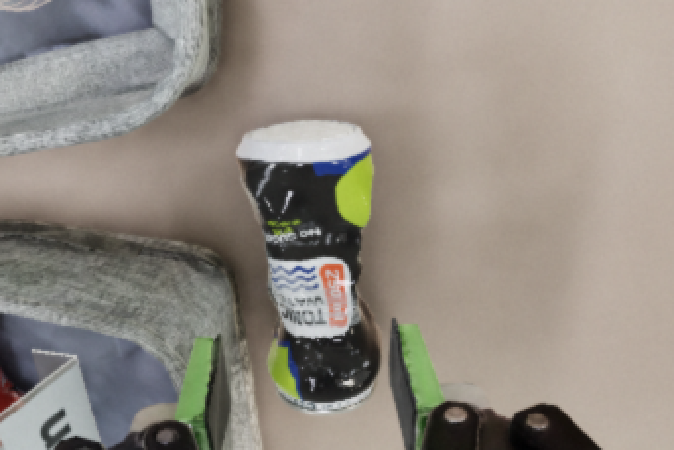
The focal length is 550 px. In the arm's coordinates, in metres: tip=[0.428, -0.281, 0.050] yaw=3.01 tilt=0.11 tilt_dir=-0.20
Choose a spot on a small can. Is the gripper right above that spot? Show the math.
Small can: pixel (292, 168)
Where the gripper would land: (318, 257)
Error right in the image: about -0.006 m
Error up in the image: about 0.041 m
Image right, in the arm's axes = (cos(yaw), sin(yaw)) = (cos(3.01), sin(3.01)) = (-0.991, 0.131)
Image up, in the arm's axes = (-sin(yaw), cos(yaw)) = (-0.131, -0.991)
Move = error right * image right + error up * image up = -0.006 * (-0.991, 0.131) + 0.041 * (-0.131, -0.991) = (0.001, -0.041) m
Target = tip + move = (0.428, -0.281) + (0.001, -0.041) = (0.429, -0.322) m
Distance to move = sqrt(0.001^2 + (-0.041)^2) = 0.041 m
Lined up (within 0.02 m)? 0.041 >= 0.02, so no
